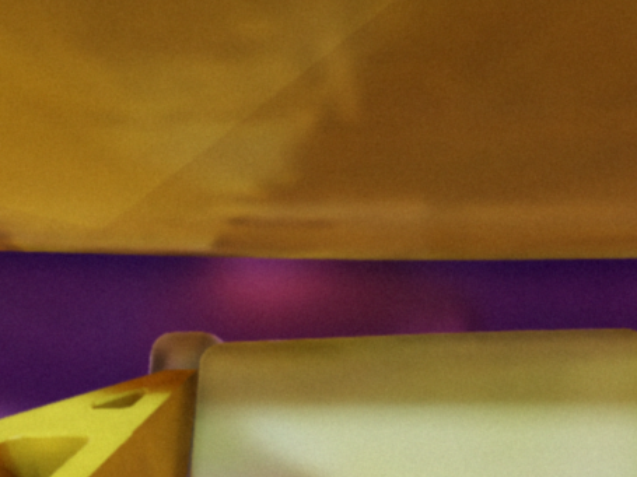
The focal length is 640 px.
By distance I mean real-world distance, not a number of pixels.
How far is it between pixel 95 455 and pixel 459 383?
1.72 inches

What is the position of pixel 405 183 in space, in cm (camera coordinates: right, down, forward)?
(1.6, -1.0, 11.5)

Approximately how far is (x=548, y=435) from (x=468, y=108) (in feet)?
0.146

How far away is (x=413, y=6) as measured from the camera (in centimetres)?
6.6

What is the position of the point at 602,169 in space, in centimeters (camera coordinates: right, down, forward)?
(4.8, -1.2, 10.4)

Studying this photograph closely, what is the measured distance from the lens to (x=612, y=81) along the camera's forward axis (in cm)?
7.7

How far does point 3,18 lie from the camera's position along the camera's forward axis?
0.246ft

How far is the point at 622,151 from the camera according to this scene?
0.097m

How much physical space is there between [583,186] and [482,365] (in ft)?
0.152

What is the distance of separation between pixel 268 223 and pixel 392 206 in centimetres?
3.0

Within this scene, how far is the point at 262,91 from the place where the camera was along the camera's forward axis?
86 millimetres

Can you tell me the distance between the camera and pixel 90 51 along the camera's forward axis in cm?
8.0

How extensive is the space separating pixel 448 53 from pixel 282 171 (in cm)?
4.6

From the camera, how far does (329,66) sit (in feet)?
0.258

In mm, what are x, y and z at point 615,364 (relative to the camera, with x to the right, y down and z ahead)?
(39, 16, 81)

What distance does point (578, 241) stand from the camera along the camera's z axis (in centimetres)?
14.5

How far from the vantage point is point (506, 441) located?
0.081m
